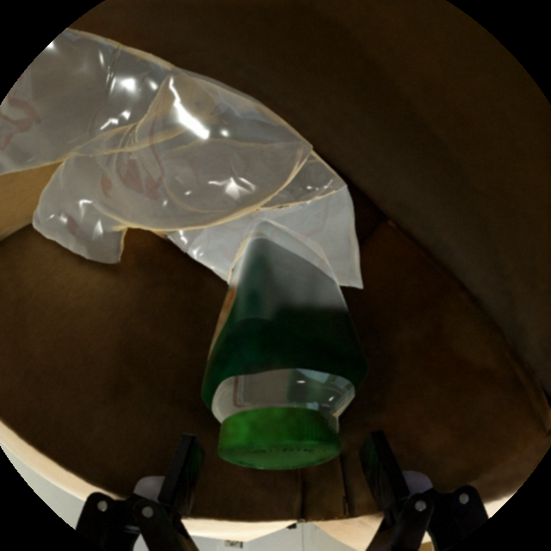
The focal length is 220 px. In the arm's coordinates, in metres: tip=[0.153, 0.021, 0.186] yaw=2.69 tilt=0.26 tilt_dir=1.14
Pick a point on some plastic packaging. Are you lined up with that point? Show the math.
Plastic packaging: pixel (136, 139)
Spot straight below the gripper: (279, 306)
Error right in the picture ≈ -0.058 m
Error up in the picture ≈ 0.125 m
Picture right, in the arm's axes = (cos(yaw), sin(yaw)) = (cos(2.69), sin(2.69)) = (-0.900, 0.436)
Picture up, in the arm's axes = (-sin(yaw), cos(yaw)) = (-0.436, -0.900)
Move = error right * picture right + error up * picture up = -0.058 * (-0.900, 0.436) + 0.125 * (-0.436, -0.900) = (-0.002, -0.138) m
New position = tip + move = (0.153, 0.021) + (-0.002, -0.138) = (0.151, -0.117) m
Length of the move = sqrt((-0.002)^2 + (-0.138)^2) = 0.138 m
Lined up (within 0.02 m)? 0.138 >= 0.02, so no
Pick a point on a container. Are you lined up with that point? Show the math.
Container: pixel (256, 347)
Spot straight below the gripper: (279, 306)
Error right in the picture ≈ -0.012 m
Error up in the picture ≈ 0.044 m, after correcting for the viewing angle (in raw pixels, the point is below the landing spot)
Picture right, in the arm's axes = (cos(yaw), sin(yaw)) = (cos(2.69), sin(2.69)) = (-0.900, 0.436)
Picture up, in the arm's axes = (-sin(yaw), cos(yaw)) = (-0.436, -0.900)
Move = error right * picture right + error up * picture up = -0.012 * (-0.900, 0.436) + 0.044 * (-0.436, -0.900) = (-0.008, -0.045) m
New position = tip + move = (0.153, 0.021) + (-0.008, -0.045) = (0.145, -0.024) m
Length of the move = sqrt((-0.008)^2 + (-0.045)^2) = 0.046 m
Lined up (within 0.02 m)? 0.046 >= 0.02, so no
